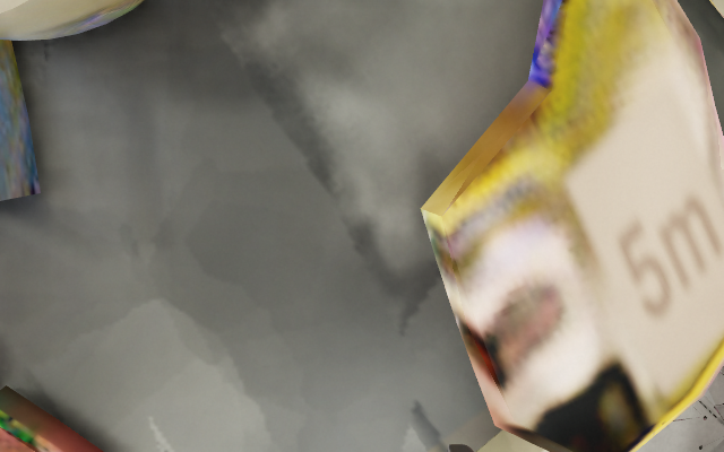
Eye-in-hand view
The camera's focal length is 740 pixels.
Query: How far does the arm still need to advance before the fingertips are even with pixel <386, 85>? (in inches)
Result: 3.0 in
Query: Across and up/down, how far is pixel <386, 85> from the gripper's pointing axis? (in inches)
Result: right: 0.4 in; up: 1.6 in
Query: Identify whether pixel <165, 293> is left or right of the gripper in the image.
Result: left
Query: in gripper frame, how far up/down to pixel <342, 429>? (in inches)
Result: down: 1.4 in
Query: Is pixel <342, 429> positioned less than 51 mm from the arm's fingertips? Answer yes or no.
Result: no
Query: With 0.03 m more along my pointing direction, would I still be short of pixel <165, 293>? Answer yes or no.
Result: yes
